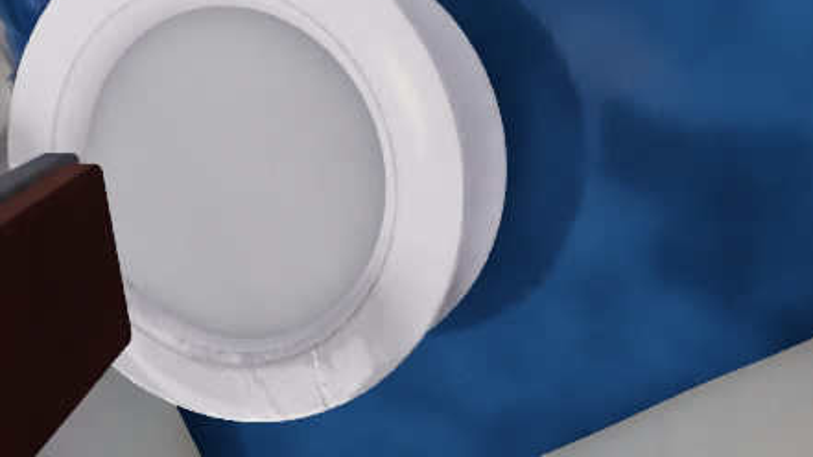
The gripper's remaining advance to be level with the downlight at (341, 150) is 0.092 m.
The side-to-side move that centers the gripper on the downlight at (341, 150) is 0.035 m left.
For alignment with the surface at (246, 432), the direction of travel is left.
To face the surface at (246, 432) head-on, the arm should shift in its camera frame down.
